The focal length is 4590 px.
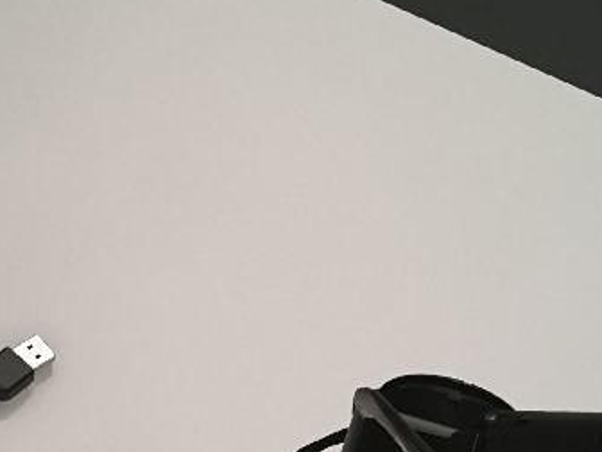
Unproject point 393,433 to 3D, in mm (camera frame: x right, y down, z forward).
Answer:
(26, 59, 1305)

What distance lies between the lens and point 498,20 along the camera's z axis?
272.7 centimetres

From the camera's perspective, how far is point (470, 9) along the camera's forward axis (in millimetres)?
2730

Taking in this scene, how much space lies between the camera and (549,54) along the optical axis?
2717 millimetres

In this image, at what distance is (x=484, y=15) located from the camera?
2.728m

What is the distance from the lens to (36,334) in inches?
68.80

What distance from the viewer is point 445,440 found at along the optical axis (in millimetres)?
1334

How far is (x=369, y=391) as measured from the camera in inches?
51.92

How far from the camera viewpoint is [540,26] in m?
2.726

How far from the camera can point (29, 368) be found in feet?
5.698
